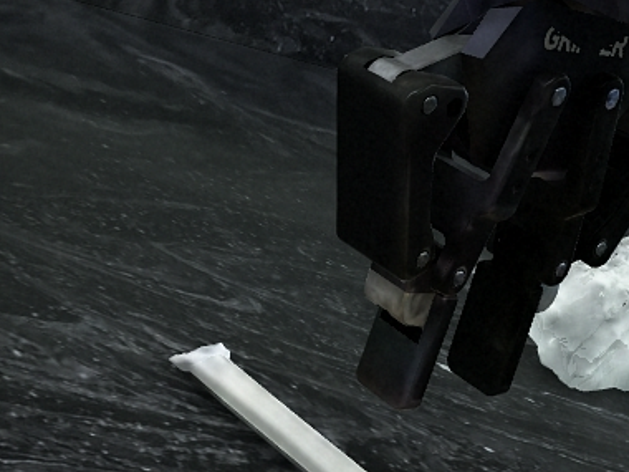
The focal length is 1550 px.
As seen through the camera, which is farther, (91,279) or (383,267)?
(91,279)

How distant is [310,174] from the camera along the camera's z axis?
79.9cm

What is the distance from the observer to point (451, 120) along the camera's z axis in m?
0.394

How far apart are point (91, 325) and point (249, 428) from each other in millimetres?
75

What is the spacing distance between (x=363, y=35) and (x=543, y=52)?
612 millimetres

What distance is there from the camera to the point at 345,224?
0.420 metres

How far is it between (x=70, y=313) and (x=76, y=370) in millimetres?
43

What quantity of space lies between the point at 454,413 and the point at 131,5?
48.7cm

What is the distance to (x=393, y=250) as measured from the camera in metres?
0.407

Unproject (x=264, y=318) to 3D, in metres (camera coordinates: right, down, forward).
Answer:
(-0.020, 0.032, 0.610)

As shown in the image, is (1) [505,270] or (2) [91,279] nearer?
(1) [505,270]

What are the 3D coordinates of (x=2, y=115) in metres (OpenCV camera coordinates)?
(-0.147, -0.057, 0.738)

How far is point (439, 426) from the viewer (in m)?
0.568

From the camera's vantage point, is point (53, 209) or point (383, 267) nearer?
point (383, 267)

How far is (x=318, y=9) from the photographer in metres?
1.006

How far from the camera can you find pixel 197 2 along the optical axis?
0.992 meters

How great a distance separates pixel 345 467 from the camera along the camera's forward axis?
1.613ft
